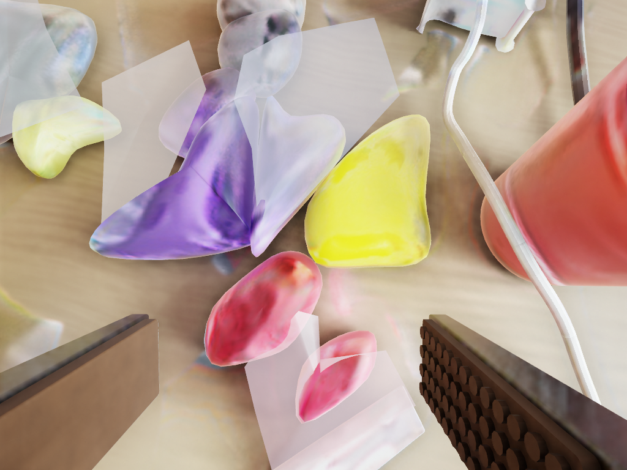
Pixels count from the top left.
How far ahead of the fingertips is the white cable at 453,130, measured along the gripper's pointing direction (cm)? Tell me briefly. -> Something like 2.9 cm.
What is the depth gap between the gripper fingertips and the dark cable at 580,47, along the approach direction only (cm)? Tell me briefly. -> Approximately 4.5 cm.
Approach-axis distance from fingertips to the spot at pixel 234,156, please. Measure in cm. Tell me briefly. -> 1.6 cm ahead.
